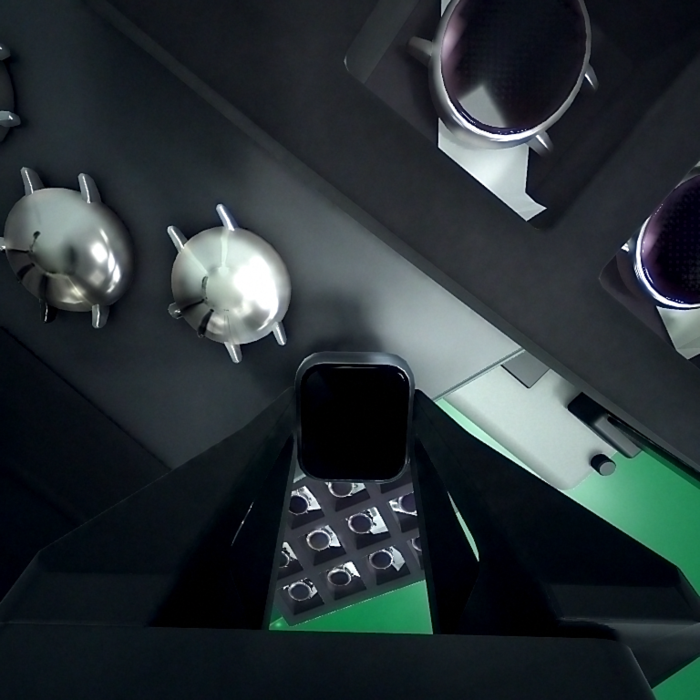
Input: How far is the surface at x=530, y=312 from me, looking through this camera?
Output: 88 mm
Input: Estimate how far from the lens the square watch at x=355, y=438 is.
Output: 110 mm
Input: Depth order question: does the surface at x=550, y=574 come after the surface at x=608, y=272 going away from the camera? Return a boolean.
Output: False
Input: What depth does the camera see the surface at x=29, y=332 at?
Output: 132 mm
